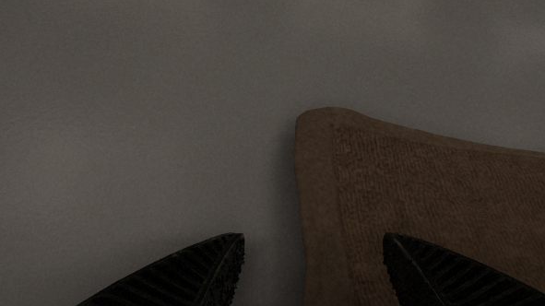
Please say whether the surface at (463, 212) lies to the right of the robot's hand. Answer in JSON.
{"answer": true}

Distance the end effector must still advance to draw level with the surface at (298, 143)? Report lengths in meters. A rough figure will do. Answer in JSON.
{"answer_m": 0.05}

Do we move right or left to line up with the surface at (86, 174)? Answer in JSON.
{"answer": "left"}

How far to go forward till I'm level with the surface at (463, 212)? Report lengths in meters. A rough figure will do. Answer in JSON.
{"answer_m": 0.03}

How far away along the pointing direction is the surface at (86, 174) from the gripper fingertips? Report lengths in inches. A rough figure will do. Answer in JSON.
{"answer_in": 1}

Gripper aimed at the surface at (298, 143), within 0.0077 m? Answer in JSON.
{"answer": false}

